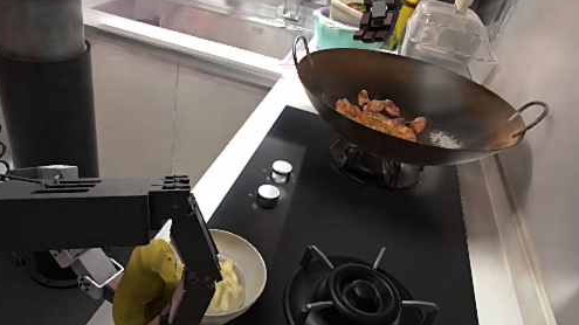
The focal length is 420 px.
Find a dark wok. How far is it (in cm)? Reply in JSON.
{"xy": [436, 91], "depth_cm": 100.5}
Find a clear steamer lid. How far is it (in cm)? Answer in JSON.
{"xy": [429, 15], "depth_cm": 106.3}
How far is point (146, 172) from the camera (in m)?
1.744
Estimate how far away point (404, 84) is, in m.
1.032
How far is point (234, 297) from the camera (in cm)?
55.7
